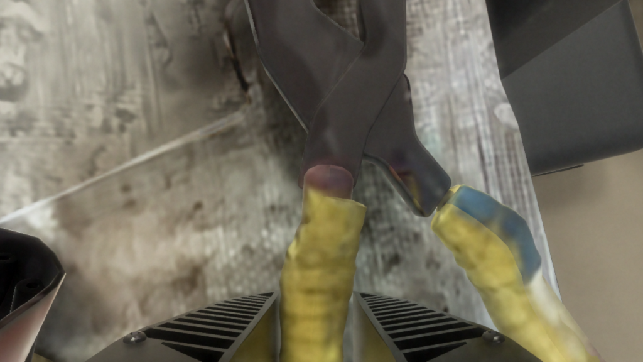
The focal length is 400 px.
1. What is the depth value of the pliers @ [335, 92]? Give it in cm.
It's roughly 10.8 centimetres from the lens.
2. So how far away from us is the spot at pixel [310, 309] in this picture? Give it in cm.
Around 9.7 centimetres.
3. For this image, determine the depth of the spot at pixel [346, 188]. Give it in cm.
Close to 10.2 centimetres.
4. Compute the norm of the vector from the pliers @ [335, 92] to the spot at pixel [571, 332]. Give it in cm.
I'd say 8.6 centimetres.
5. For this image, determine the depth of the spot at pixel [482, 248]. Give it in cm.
9.8 centimetres.
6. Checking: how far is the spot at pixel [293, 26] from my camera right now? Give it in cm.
The spot at pixel [293, 26] sits about 11.0 centimetres away.
